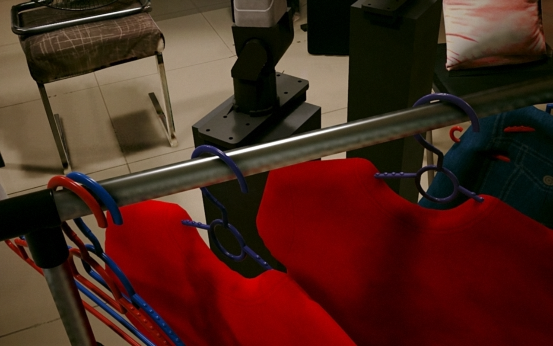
How far away from the viewer does the chair at (121, 46) sit, in cm? Number only. -> 188.9
Which object has the greater depth, the purple hanger at (474, 197) or the point at (104, 190)? -> purple hanger at (474, 197)
How far is the indigo hanger at (204, 226) from me, looking through this camera, in cm? Number only. -> 56.4
camera to the point at (464, 188) distance pls
[cm] Number only. -> 58.9
Pick the nearer of the point at (407, 103) and the point at (214, 99). -> point at (407, 103)
Let me check the distance from the point at (311, 108) to the indigo hanger at (204, 226). [cm] Number only. -> 42.6
What's the straight distance from the point at (214, 99) over to the chair at (121, 46), in cm? Number only. -> 60.7
Estimate the camera's range to the point at (330, 110). [cm] Number only. -> 234.2
